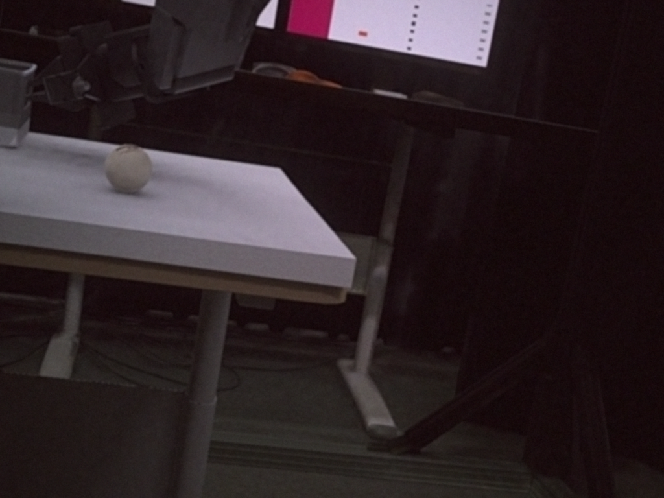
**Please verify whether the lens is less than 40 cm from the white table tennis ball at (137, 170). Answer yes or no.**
no

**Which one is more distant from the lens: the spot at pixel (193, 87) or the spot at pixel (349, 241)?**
spot at pixel (349, 241)

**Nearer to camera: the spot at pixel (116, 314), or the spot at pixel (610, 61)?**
spot at pixel (610, 61)

